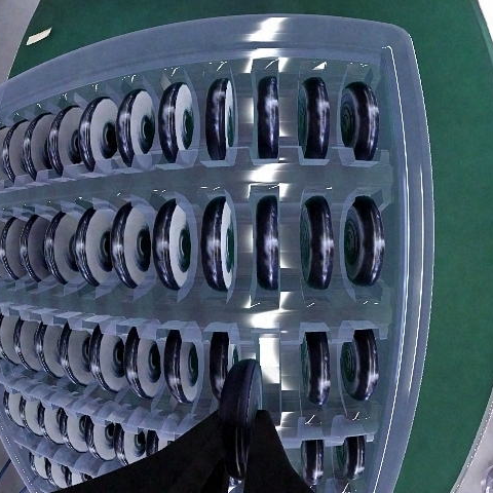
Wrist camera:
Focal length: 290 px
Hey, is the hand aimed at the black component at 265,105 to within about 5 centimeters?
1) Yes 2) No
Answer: 2
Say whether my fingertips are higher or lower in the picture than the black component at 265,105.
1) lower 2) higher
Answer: 1
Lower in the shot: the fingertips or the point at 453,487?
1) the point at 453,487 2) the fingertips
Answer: 1
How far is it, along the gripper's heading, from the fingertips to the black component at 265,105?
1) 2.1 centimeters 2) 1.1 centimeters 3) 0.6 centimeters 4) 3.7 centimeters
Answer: 4
